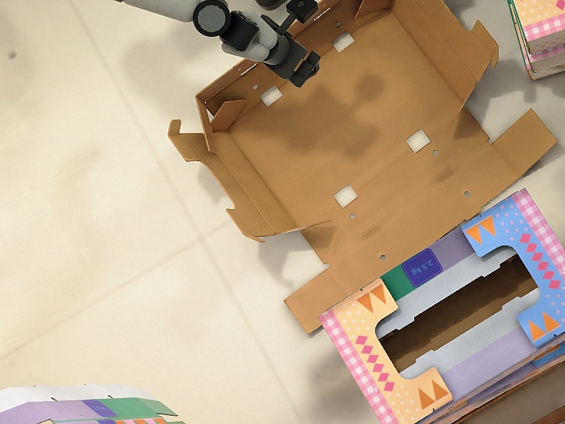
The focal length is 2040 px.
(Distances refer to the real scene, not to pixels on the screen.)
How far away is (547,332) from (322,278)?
0.566m

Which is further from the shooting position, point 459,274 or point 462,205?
point 462,205

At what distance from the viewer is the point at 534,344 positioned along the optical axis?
3.441 m

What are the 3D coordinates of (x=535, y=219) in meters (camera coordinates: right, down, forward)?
(0.432, 0.013, 3.480)

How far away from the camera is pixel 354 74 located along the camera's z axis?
391.4cm

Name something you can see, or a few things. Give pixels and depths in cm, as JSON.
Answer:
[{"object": "colourful box", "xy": [499, 303], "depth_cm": 356.2}]

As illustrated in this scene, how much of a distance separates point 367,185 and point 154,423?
0.702 metres

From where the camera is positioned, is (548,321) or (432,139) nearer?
(548,321)

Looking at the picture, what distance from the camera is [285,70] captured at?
356.0 centimetres

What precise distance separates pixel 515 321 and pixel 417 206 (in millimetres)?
452

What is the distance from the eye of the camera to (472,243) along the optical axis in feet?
11.437

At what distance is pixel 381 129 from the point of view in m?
3.885

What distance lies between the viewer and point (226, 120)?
3908 millimetres

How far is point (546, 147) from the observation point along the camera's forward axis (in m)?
3.775

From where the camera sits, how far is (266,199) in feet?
12.726

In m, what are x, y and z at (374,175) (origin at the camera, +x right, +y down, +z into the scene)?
(0.174, -0.069, 3.874)

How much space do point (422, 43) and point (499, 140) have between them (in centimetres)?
23.7
